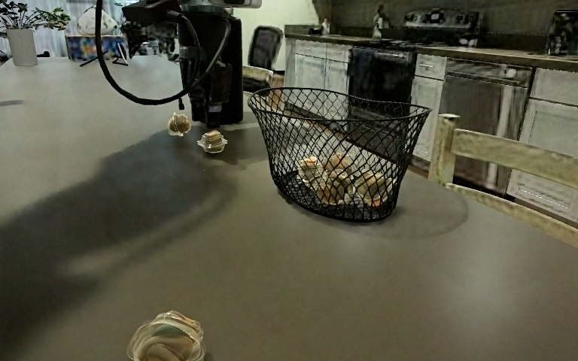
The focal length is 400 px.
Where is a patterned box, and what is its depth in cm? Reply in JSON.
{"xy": [75, 43], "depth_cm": 172.5}
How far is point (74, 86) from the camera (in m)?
1.14
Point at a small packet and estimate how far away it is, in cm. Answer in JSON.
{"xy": [210, 144], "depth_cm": 58.9}
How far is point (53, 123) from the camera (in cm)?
75.4
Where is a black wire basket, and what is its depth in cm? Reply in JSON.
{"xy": [394, 197], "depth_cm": 43.3}
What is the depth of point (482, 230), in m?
0.41
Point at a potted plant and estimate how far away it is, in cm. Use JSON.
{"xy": [51, 18], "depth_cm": 156.6}
